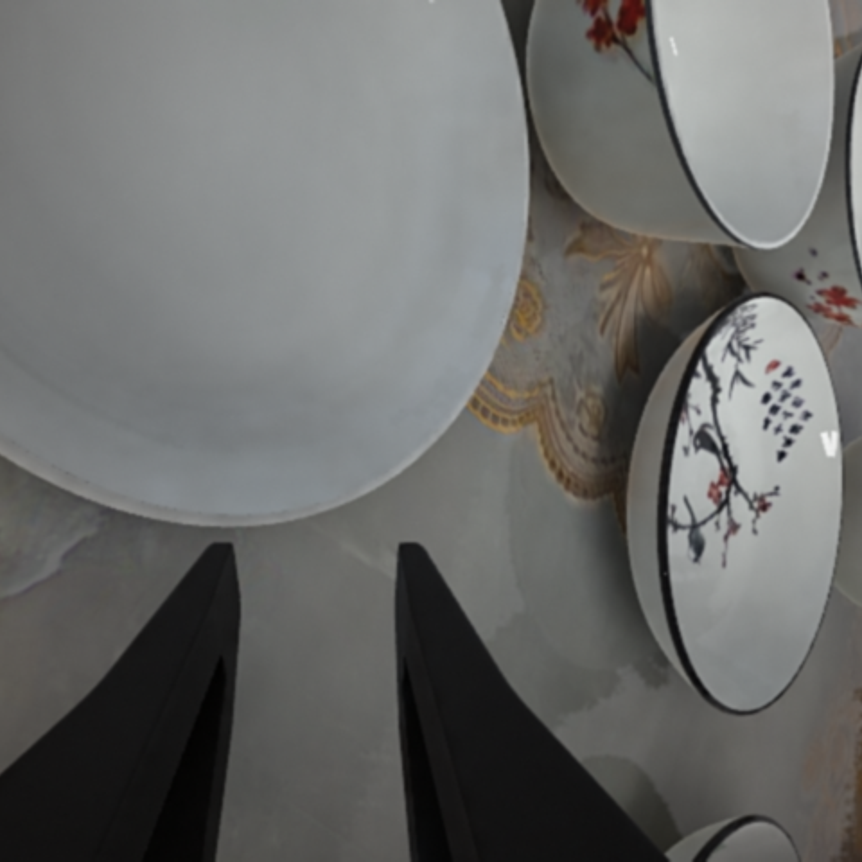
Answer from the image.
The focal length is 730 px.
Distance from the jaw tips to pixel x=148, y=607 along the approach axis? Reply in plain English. Still 4.3 cm.
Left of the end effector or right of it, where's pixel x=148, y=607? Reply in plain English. My answer: left.
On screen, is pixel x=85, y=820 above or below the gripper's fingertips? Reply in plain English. Pixel x=85, y=820 appears below the gripper's fingertips in the photo.
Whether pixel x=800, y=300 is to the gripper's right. yep
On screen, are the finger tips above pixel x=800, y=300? Nope.
